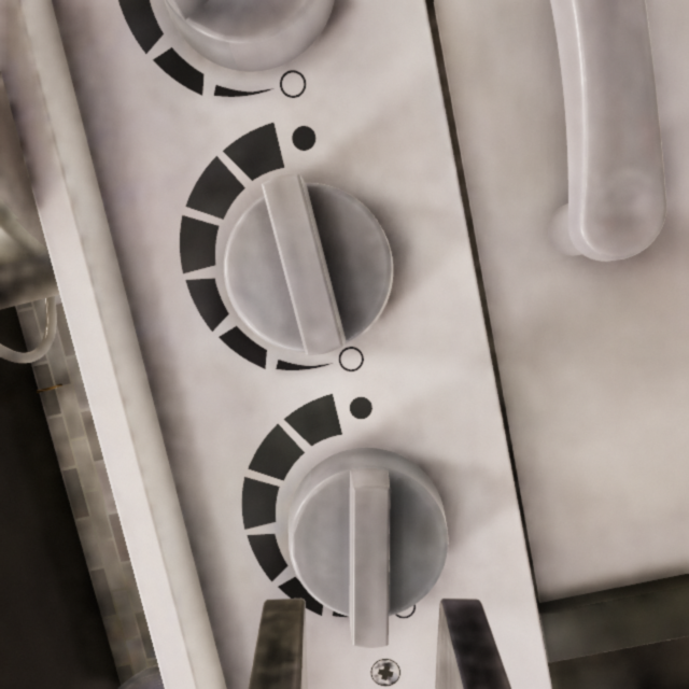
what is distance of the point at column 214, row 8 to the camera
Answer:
approximately 10.9 cm
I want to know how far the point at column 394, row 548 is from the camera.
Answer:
approximately 12.2 cm
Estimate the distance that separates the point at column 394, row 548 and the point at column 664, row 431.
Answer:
approximately 8.2 cm
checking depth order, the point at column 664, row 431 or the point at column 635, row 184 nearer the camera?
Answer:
the point at column 635, row 184
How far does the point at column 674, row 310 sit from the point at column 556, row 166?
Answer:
approximately 5.1 cm
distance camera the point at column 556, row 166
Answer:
approximately 12.8 cm
